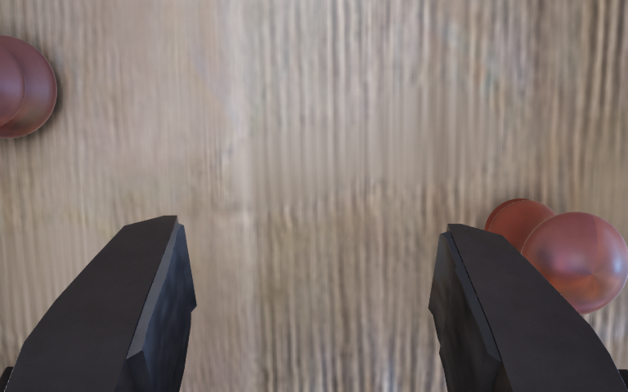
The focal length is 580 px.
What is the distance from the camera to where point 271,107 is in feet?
0.660

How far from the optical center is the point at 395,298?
0.210 meters

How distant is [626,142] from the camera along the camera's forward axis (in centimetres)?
20.1

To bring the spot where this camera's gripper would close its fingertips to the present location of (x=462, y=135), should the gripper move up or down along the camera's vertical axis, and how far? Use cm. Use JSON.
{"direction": "up", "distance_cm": 3.5}

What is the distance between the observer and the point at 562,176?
203 millimetres

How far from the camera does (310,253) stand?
0.208 meters

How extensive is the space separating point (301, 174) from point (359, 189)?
2.1 centimetres

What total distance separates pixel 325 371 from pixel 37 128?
134 mm

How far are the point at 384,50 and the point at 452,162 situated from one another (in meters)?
0.046

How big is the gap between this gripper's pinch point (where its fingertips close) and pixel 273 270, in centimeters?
9.1

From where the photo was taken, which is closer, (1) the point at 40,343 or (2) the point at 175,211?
(1) the point at 40,343

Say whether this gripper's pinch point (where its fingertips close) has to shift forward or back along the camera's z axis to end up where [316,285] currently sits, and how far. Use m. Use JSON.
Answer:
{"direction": "forward", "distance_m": 0.089}

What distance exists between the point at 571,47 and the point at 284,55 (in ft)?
0.324

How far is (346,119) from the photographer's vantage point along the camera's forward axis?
0.661ft

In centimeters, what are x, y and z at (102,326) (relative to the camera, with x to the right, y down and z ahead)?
(-3.2, 1.9, 8.6)

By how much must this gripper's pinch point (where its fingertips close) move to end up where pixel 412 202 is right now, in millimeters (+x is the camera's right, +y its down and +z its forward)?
(35, -11, 84)

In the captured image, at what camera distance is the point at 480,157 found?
203mm

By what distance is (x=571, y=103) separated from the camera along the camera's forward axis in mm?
200

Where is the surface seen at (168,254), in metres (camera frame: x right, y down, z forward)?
(-0.026, 0.010, 0.102)

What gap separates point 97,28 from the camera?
0.199 m

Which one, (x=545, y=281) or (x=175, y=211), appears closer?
(x=545, y=281)

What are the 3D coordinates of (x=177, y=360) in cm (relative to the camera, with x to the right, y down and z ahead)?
(-2.5, 3.0, 10.5)

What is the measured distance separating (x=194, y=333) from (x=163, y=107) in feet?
0.273

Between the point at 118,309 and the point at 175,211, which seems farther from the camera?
the point at 175,211

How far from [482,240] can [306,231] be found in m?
0.104
